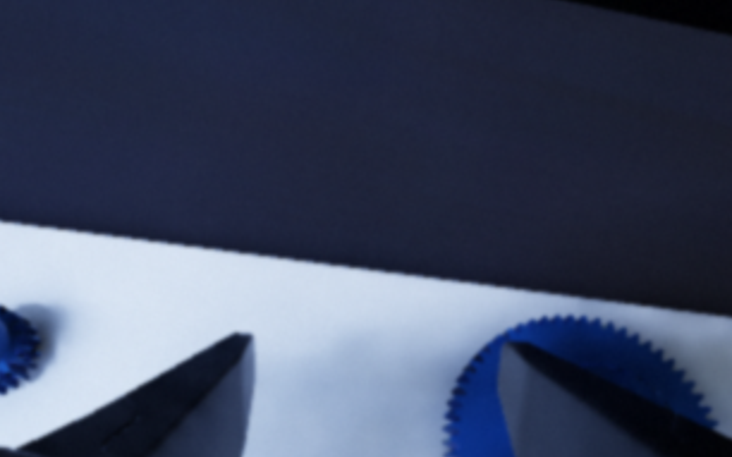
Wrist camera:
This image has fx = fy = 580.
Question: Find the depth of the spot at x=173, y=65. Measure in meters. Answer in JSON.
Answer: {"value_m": 0.194}

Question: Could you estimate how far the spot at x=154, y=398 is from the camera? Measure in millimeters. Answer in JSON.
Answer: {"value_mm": 73}

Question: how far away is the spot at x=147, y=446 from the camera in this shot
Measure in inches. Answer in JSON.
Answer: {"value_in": 2.3}

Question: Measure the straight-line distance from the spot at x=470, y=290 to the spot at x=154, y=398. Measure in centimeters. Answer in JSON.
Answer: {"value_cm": 10.3}

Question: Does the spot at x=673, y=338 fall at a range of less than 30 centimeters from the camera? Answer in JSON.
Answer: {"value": true}

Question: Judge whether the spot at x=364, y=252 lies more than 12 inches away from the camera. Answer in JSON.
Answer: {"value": false}

